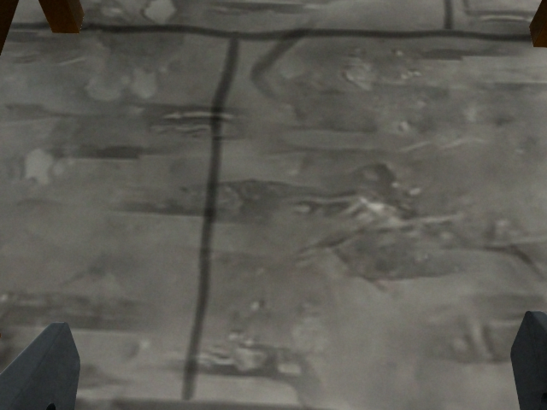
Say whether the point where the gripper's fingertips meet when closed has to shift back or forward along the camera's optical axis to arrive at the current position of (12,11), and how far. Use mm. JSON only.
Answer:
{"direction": "forward", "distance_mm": 684}

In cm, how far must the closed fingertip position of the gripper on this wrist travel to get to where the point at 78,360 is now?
4.5

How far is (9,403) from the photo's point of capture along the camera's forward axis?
0.096 metres

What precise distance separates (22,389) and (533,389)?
90 millimetres

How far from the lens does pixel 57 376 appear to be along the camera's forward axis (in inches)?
4.55

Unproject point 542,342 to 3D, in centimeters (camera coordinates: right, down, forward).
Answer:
(4.9, 2.5, 11.2)

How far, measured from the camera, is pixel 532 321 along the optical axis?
0.382ft

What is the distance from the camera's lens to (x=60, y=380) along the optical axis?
0.384 feet

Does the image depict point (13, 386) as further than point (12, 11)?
No

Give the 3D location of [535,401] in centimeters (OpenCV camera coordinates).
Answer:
(4.9, 3.6, 11.5)

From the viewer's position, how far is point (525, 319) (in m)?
0.120

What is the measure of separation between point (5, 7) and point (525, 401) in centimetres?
82.6

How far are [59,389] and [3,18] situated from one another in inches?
30.76

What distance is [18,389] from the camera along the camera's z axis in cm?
10.0

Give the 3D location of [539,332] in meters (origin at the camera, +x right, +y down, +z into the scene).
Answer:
(0.049, 0.023, 0.113)

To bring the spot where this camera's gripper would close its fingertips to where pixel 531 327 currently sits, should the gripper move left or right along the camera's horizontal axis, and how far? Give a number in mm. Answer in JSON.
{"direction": "right", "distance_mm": 44}

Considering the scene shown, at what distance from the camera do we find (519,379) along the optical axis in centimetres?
12.3

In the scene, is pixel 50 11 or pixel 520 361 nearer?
pixel 520 361

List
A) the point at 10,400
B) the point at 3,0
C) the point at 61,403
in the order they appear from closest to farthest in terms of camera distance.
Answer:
1. the point at 10,400
2. the point at 61,403
3. the point at 3,0

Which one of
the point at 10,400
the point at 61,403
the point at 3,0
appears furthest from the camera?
the point at 3,0

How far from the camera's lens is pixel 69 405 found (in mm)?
122

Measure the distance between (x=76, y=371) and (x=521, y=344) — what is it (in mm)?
89

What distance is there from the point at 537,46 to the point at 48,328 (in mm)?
1047

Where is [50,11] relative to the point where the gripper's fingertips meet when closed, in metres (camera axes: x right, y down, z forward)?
(-0.358, -0.333, 0.863)

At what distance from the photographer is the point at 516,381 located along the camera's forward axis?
124 mm

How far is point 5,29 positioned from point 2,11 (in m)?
0.022

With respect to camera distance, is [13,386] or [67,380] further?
[67,380]
